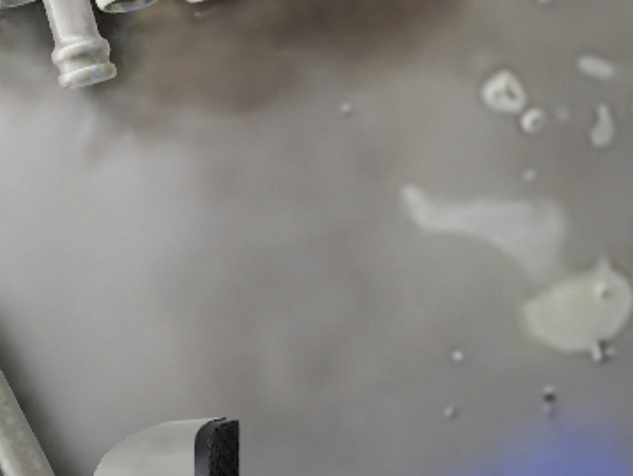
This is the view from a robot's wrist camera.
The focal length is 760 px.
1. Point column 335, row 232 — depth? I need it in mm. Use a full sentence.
Relative to the camera, point column 335, row 232 sits at a depth of 210mm.
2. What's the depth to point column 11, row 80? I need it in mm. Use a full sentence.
Judging by eye, point column 11, row 80 is 196mm from the camera.
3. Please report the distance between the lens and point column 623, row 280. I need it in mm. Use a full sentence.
The z-distance from the camera to point column 623, row 280 is 218mm.
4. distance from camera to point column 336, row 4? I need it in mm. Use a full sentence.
In camera coordinates, point column 336, row 4 has a depth of 199mm.
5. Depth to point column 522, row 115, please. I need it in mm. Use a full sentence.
Judging by eye, point column 522, row 115 is 208mm from the camera.
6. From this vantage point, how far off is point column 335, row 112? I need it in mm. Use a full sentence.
Relative to the camera, point column 335, row 112 sits at a depth of 204mm.
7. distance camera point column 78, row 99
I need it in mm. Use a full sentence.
From where the picture was taken, point column 78, row 99 is about 198mm away.
